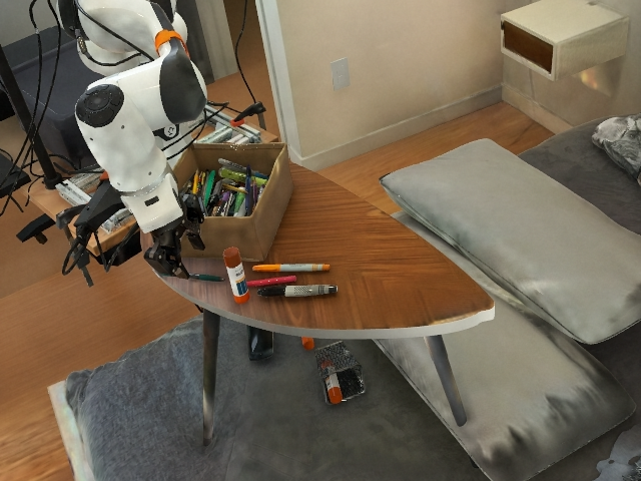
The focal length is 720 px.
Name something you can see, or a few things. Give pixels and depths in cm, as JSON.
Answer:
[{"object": "white glue stick", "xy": [236, 279], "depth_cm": 118.0}, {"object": "black mesh container", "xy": [333, 352], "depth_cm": 161.2}, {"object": "light grey pillow", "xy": [548, 268], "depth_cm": 151.9}]

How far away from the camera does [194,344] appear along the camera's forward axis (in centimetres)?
177.7

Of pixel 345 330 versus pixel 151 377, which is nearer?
pixel 345 330

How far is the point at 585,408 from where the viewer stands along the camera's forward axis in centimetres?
139.8

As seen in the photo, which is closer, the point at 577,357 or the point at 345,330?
the point at 345,330

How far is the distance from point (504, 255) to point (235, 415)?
27.48 inches

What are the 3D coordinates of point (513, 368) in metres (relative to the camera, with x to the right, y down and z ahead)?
(0.386, 0.256, 1.436)

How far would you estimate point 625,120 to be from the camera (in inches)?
84.97

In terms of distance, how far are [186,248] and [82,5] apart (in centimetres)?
44.3

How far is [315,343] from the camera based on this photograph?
1.733m

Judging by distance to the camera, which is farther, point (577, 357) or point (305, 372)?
point (305, 372)

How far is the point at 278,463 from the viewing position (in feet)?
4.921

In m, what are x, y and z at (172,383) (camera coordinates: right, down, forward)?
(-0.355, 0.343, 1.723)

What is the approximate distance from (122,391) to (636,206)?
56.33 inches

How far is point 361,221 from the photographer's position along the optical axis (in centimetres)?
133.4

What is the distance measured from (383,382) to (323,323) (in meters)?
0.526

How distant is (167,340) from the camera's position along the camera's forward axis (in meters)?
1.824

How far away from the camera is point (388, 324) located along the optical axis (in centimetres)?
113.2
